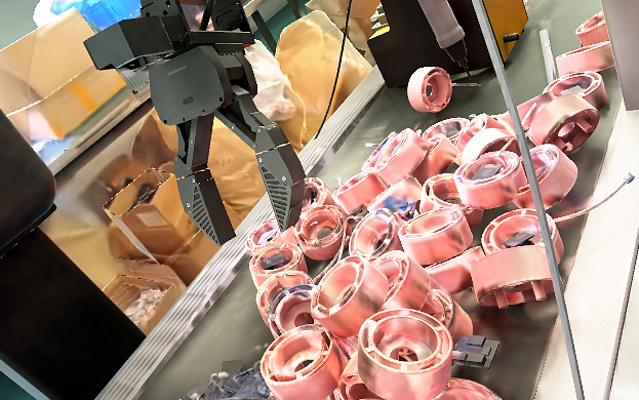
- please estimate depth for the open carton at pixel 167,227
Tell me briefly.
- Somewhere near 182.8 cm.
- What's the z-distance of the pink round housing at pixel 415,328 from the camera? Tell me briefly.
- Close to 32.8 cm.
- how far the point at 329,334 from the pink round housing at pixel 415,328
Answer in a sentence.
- That's roughly 6.7 cm.
- What's the 3D distance the open carton at pixel 167,227 to the point at 269,269? Tell me briefly.
- ~139.1 cm
